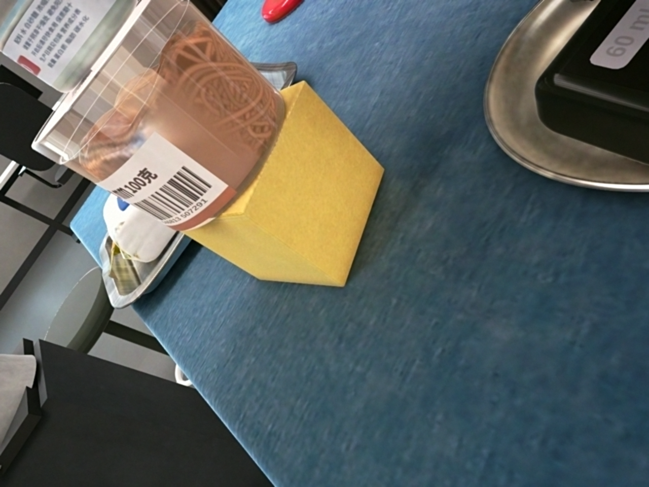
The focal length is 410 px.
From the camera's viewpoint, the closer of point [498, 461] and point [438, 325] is point [498, 461].
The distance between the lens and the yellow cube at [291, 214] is 6.9 inches.
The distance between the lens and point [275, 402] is 7.4 inches.
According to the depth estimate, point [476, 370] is 5.4 inches from the camera.
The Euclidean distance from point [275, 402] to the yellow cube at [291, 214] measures 3.5 inches.
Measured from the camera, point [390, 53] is 11.0 inches away.
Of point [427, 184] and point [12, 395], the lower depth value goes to point [427, 184].
